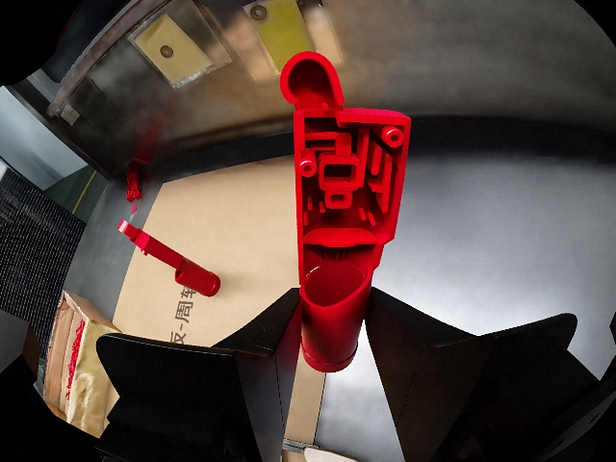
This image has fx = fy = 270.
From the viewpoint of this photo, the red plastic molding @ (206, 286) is 24.9 cm away.
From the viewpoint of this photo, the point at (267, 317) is 7.4 cm away.
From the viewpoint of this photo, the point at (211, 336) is 24.2 cm away.
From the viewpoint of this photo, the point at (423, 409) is 5.2 cm away.
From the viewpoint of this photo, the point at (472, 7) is 14.2 cm away.
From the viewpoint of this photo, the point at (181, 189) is 37.9 cm away.
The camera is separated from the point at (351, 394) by 18.0 cm.
